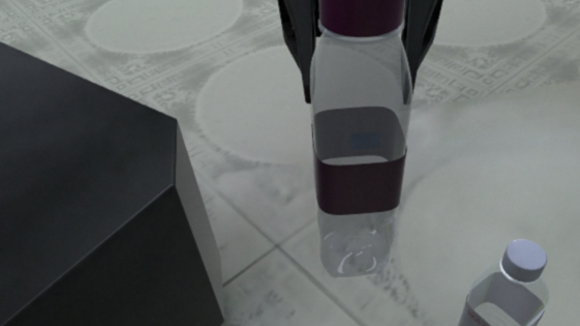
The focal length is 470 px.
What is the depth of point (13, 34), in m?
1.121
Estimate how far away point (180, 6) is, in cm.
118.3
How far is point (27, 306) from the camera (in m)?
0.291
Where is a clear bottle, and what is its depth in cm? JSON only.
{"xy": [356, 120], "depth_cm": 21.9}
